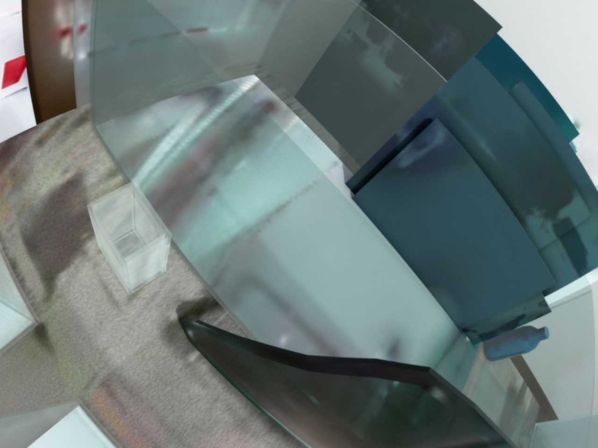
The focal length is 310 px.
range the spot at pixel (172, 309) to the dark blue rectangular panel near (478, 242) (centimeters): 40.9
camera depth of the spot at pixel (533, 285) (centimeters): 36.1
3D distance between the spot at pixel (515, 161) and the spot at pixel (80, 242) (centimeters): 53.7
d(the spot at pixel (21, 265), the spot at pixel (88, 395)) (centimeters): 15.6
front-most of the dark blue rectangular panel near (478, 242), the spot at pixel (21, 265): spot at pixel (21, 265)
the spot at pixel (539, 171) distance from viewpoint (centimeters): 31.3
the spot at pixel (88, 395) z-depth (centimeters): 21.9
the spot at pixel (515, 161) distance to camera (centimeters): 33.0
